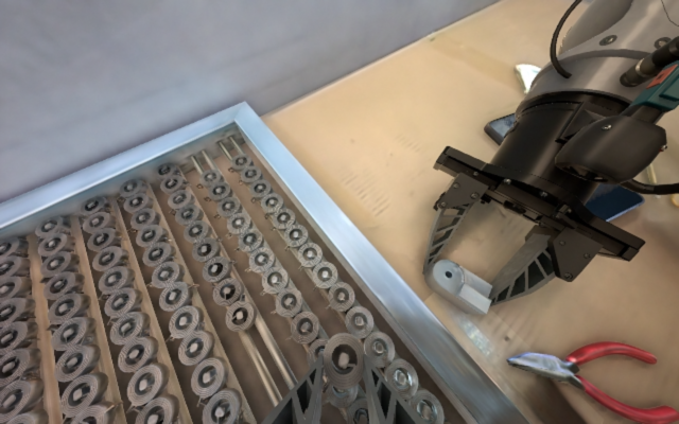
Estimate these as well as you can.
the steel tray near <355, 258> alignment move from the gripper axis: 0.011 m right and 0.033 m up
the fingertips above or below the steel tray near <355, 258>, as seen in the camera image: below
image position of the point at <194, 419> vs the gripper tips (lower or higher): lower
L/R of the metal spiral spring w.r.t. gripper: left
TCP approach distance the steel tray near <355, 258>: 0.068 m
